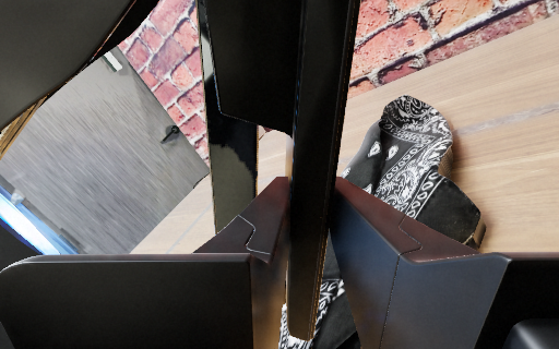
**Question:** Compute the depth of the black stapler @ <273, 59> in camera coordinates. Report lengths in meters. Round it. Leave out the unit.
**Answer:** 0.07

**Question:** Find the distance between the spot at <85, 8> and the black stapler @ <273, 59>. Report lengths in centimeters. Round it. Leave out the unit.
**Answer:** 4

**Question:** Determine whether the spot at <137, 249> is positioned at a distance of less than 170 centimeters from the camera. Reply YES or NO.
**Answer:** YES

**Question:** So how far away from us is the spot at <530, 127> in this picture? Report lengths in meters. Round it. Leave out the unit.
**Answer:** 0.33

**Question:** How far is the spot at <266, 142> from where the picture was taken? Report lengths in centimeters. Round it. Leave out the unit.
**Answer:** 89

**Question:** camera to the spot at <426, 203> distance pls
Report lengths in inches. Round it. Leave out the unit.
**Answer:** 11

